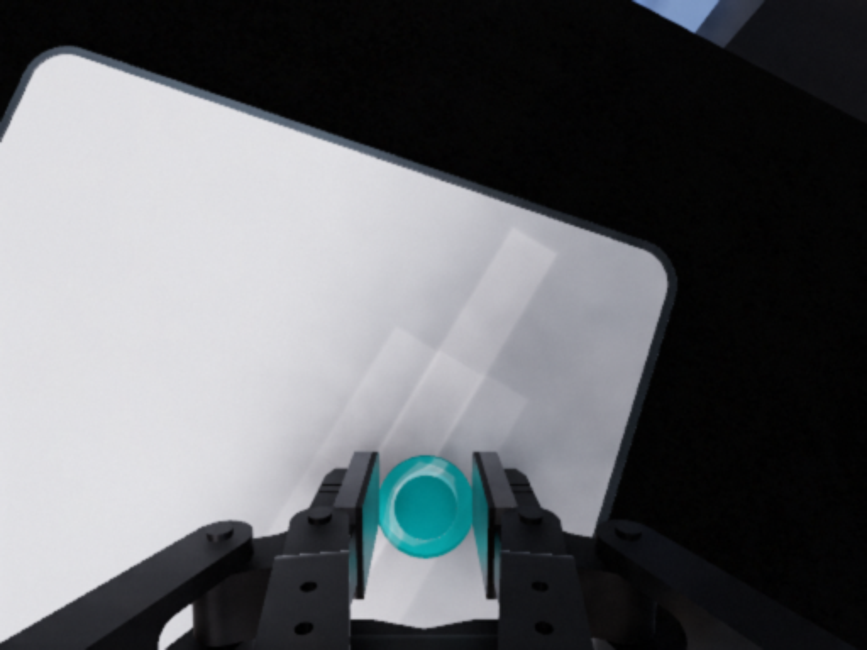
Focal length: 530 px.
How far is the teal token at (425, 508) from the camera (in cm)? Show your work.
Actual span ≈ 2.9 cm
Edges: (425, 455), (425, 558)
Apparent span = 558 - 455 = 103 px
Depth = focal length × actual span / apparent span = 530 × 2.9 / 103 = 14.9 cm
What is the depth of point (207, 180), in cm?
17.6
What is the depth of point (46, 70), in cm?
18.0
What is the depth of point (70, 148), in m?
0.177
